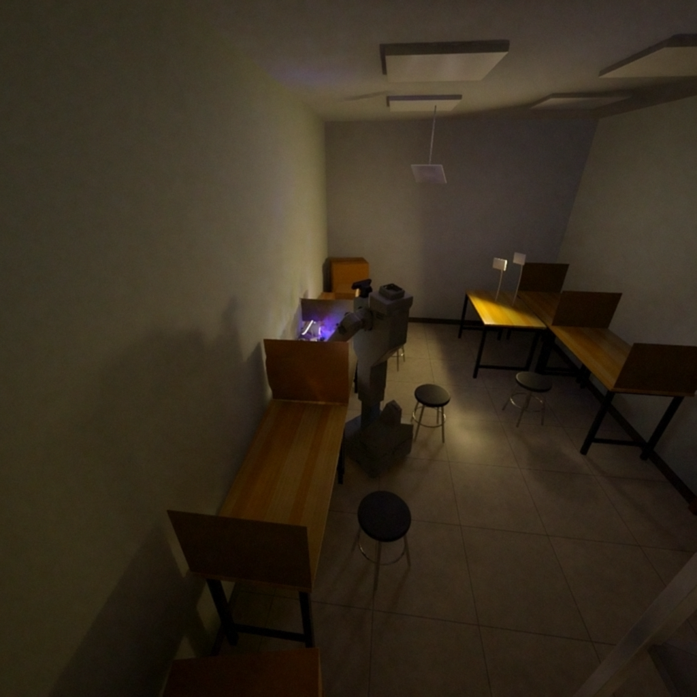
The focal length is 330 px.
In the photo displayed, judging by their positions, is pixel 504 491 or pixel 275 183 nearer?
pixel 275 183

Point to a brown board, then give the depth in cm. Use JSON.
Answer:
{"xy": [311, 365], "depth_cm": 231.3}

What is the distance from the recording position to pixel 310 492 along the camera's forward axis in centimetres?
176.8

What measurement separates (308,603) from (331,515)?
0.994 m

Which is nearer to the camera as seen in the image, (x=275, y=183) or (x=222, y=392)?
(x=222, y=392)

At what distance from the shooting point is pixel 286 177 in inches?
106.03

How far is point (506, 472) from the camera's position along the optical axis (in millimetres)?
2818

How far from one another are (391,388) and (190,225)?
2951 mm

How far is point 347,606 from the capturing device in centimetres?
195.5

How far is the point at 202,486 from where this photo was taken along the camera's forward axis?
1.532 m

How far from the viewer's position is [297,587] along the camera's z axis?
1.367m

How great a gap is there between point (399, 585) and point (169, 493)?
1554 mm

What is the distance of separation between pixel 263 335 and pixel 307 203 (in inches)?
75.20

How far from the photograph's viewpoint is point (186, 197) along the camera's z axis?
1.302 metres

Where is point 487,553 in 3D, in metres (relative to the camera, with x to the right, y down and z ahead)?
(0.926, 1.367, 2.229)

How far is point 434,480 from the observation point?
2.741m

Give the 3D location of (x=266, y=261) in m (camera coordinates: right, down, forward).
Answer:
(-0.565, -0.602, 2.294)
